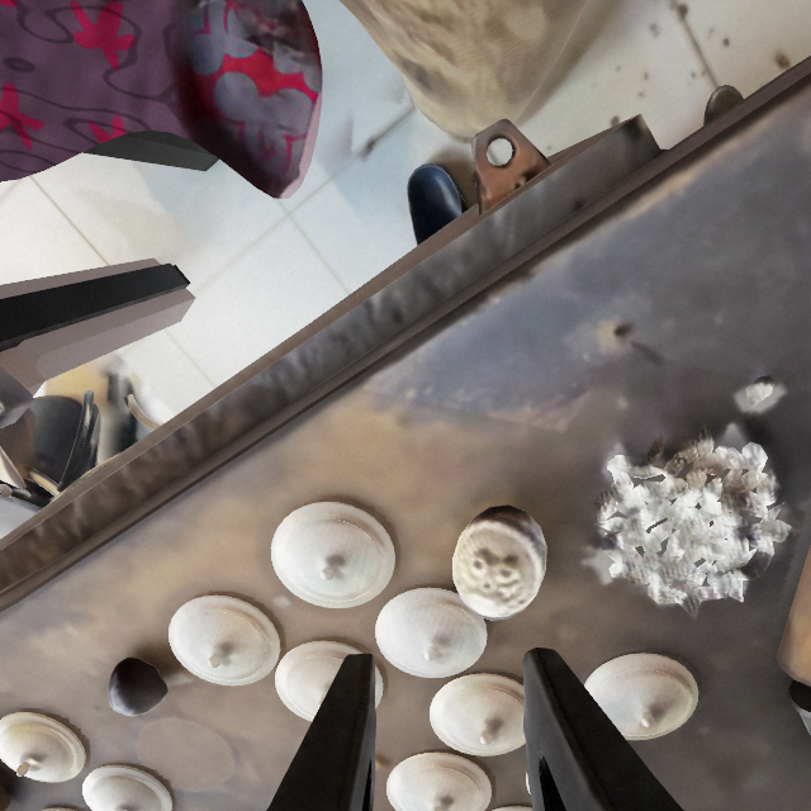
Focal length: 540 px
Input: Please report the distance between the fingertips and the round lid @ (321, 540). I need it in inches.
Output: approx. 1.6 in
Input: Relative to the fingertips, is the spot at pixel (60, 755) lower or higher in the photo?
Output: lower
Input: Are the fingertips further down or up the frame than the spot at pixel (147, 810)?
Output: up
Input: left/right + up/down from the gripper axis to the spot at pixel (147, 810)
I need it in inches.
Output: 3.3 in to the left, then 3.5 in down
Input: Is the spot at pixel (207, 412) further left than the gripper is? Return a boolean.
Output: true
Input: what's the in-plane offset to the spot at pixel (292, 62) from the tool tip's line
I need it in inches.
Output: 3.5 in to the left, then 5.7 in up
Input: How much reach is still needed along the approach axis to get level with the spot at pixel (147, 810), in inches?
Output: approx. 1.1 in
